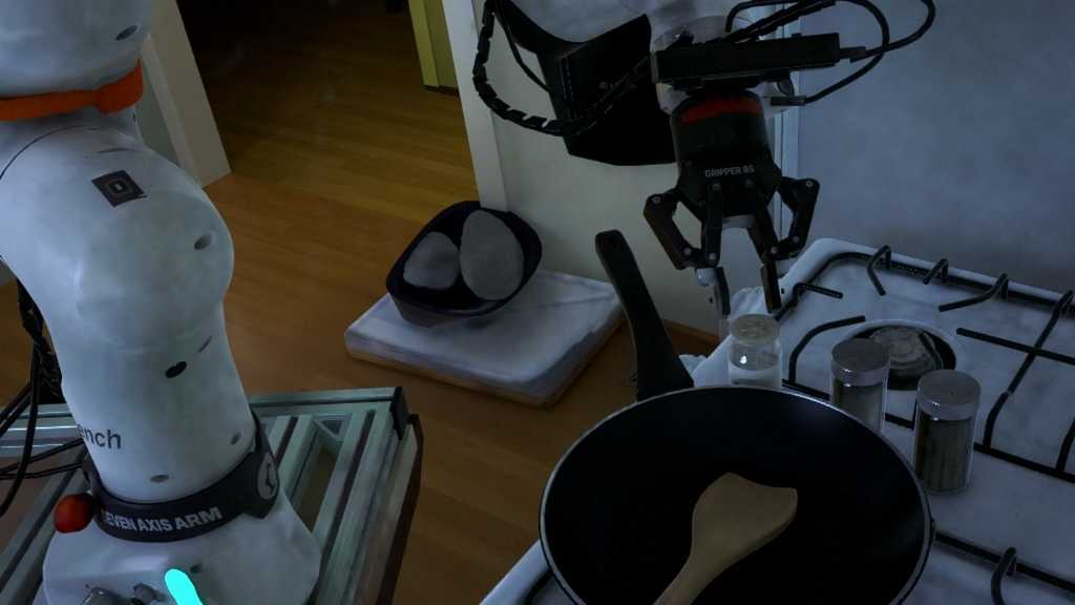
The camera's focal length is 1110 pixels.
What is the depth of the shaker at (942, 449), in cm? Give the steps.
Actual size ≈ 4.2 cm
Edges: (913, 446), (971, 453)
Size in pixels = √((971 - 913)² + (453 - 446)²) = 58 px
Distance from the camera = focal length × actual size / size in pixels = 1110 × 4.2 / 58 = 80.4 cm
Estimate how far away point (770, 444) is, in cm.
86.8
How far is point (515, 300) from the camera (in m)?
2.74
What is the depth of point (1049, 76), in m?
1.04
